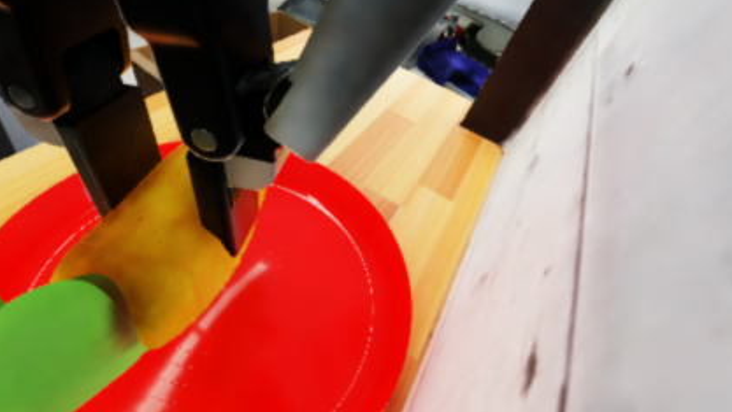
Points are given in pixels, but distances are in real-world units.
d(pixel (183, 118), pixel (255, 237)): 14.1 centimeters
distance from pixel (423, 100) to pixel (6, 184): 31.3 centimeters
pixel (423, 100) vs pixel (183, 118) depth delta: 29.5 centimeters
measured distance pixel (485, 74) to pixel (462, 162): 157.2 centimeters
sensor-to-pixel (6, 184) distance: 19.2 centimeters
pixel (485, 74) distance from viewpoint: 169.6 centimeters
